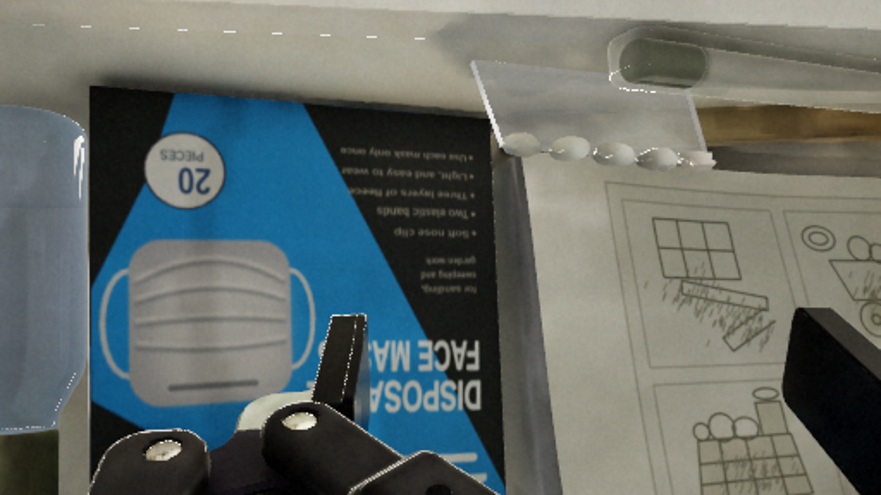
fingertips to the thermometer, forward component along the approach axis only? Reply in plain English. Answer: Close to 5.3 cm.
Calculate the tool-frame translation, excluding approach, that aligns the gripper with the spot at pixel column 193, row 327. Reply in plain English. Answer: The alignment correction needed for the spot at pixel column 193, row 327 in the gripper's frame is 9.8 cm to the left and 2.4 cm down.
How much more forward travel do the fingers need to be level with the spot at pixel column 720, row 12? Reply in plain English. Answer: Roughly 5.1 cm.
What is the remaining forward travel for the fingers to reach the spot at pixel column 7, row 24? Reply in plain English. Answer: About 3.8 cm, forward only.
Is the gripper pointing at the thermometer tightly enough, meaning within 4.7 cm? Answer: no
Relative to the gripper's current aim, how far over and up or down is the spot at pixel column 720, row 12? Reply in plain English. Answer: Go 4.5 cm to the right and 6.4 cm up.
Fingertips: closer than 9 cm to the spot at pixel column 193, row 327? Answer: no
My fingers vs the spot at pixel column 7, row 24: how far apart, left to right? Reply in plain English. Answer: Maybe 12.9 cm to the left.
